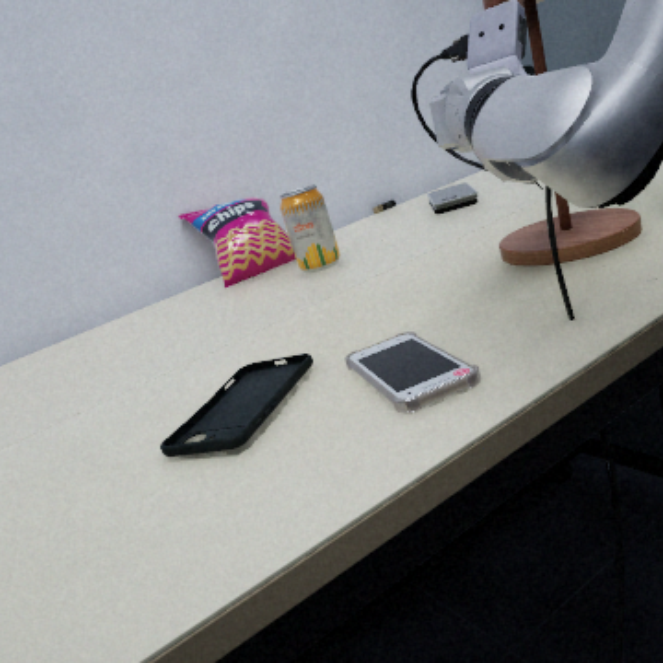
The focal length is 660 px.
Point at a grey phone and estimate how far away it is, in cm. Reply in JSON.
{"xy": [463, 192], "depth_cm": 111.1}
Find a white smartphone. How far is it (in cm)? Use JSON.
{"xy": [422, 382], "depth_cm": 46.2}
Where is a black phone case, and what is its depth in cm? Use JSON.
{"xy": [264, 380], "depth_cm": 58.0}
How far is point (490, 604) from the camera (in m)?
1.32
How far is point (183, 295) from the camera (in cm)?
108.3
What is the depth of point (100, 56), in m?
1.01
